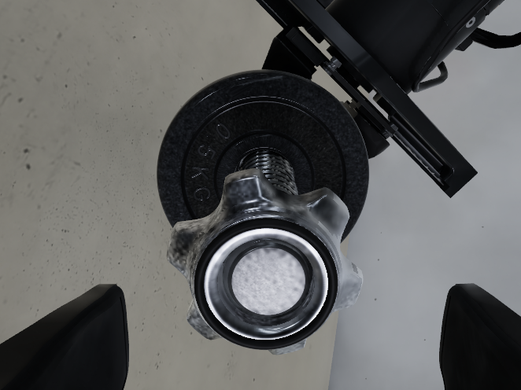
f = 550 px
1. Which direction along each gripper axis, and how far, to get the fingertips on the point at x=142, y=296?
left: 0.114m / down: 0.145m / forward: 0.263m
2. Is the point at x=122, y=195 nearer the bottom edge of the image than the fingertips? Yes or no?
no
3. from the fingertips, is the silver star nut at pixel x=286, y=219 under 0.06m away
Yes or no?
yes
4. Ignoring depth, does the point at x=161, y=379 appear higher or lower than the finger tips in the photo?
lower
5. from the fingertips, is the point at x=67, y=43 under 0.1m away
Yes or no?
no
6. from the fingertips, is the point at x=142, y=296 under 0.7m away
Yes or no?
yes
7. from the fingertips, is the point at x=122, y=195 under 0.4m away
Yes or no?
yes
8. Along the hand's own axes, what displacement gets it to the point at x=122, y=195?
left: 0.126m / down: 0.071m / forward: 0.278m
